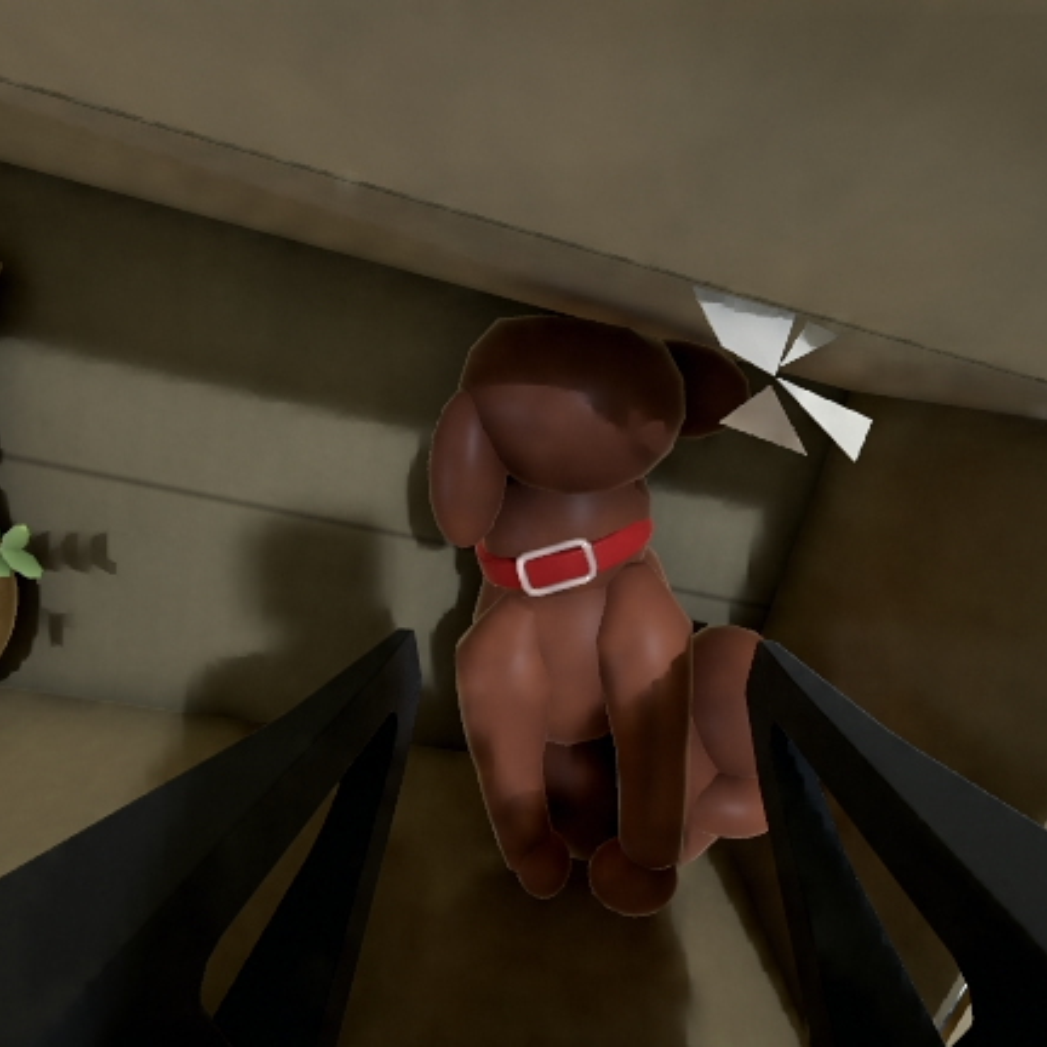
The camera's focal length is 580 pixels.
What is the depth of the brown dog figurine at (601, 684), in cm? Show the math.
True size ≈ 11.9 cm
Endpoints: (583, 317), (613, 911)
Size in the image = √((613 - 583)² + (911 - 317)²) = 595 px
Depth = focal length · true size / size in the image = 580 · 11.9 / 595 = 11.6 cm
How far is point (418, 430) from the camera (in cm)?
16.0
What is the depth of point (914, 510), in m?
0.133
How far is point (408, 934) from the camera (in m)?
0.131
